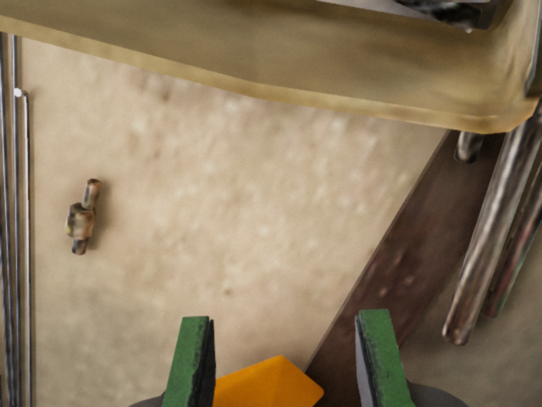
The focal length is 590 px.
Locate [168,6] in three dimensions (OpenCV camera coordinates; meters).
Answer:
(-0.037, -0.071, 0.211)

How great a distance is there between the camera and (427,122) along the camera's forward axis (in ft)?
0.55

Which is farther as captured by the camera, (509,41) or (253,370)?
(253,370)

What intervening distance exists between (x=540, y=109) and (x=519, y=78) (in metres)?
0.07

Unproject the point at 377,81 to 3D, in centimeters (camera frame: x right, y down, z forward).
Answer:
(3.3, -3.7, 18.0)

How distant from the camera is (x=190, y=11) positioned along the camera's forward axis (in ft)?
0.70

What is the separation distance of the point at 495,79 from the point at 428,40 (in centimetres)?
4.0

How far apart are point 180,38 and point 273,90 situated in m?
0.04

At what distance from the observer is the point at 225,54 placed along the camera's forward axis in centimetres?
18.7

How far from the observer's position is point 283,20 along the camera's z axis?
0.725 ft

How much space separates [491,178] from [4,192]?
22.4 cm

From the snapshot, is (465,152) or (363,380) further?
(465,152)

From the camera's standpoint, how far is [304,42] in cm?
20.4

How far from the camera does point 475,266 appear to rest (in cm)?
27.0

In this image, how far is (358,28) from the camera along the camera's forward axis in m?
0.22

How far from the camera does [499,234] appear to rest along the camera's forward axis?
0.856ft

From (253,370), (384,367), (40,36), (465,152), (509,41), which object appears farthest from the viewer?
(253,370)
